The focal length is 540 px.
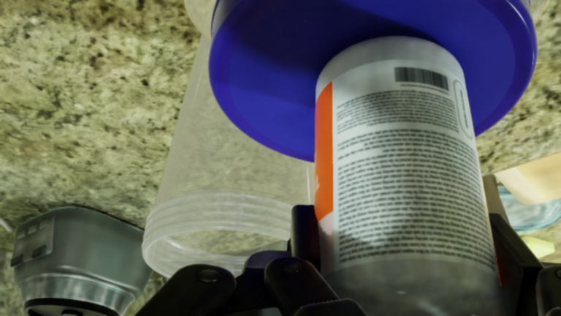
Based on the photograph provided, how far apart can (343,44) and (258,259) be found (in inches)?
3.03

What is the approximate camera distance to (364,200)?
141 millimetres

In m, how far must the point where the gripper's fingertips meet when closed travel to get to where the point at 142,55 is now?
0.326

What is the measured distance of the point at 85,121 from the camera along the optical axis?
0.529 metres

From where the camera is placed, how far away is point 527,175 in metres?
0.763

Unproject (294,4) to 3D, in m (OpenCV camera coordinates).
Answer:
(0.004, -0.046, 0.161)

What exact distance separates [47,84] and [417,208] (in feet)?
1.405

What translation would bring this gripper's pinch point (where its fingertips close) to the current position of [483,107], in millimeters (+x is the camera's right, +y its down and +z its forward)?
(40, -42, 27)

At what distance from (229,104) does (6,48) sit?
32.1 cm

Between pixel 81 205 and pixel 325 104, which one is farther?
pixel 81 205

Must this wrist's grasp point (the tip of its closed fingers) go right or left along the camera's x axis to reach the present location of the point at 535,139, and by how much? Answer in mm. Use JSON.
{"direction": "right", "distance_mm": 209}

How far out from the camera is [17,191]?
664mm

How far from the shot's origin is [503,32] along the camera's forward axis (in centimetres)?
16.8

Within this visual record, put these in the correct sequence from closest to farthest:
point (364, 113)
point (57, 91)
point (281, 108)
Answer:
point (364, 113) → point (281, 108) → point (57, 91)

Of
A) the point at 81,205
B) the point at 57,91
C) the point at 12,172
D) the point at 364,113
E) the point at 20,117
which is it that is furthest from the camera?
the point at 81,205

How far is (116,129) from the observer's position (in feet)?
1.763

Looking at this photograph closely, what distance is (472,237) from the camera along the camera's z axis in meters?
0.136

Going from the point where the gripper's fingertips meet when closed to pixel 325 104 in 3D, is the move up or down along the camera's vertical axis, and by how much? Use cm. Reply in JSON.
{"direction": "up", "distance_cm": 4.0}

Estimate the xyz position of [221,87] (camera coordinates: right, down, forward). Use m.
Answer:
(-0.021, -0.026, 0.197)

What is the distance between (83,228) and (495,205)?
52.5cm

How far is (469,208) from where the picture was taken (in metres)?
0.140

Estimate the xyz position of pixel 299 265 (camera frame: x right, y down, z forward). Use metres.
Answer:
(0.004, 0.025, 0.125)

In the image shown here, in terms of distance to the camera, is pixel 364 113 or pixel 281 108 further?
pixel 281 108

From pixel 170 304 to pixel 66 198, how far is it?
0.618 meters

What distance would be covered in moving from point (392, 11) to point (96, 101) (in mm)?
393

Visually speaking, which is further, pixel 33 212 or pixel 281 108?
pixel 33 212

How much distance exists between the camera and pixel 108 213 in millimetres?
708
